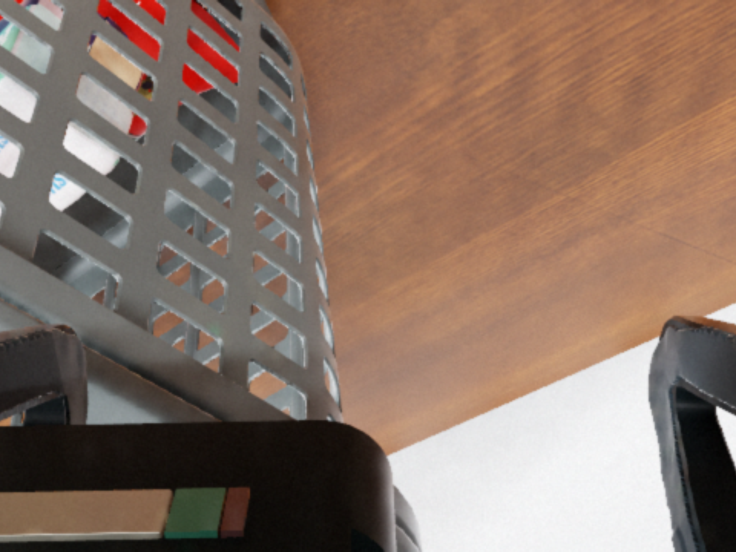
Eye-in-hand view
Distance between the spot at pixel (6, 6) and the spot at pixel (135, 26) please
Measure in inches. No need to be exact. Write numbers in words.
Six inches
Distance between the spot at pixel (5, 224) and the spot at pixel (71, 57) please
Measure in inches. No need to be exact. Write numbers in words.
Three inches
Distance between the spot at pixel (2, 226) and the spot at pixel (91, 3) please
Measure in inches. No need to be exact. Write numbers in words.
Four inches
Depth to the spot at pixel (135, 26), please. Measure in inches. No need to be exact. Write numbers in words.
Seventeen inches
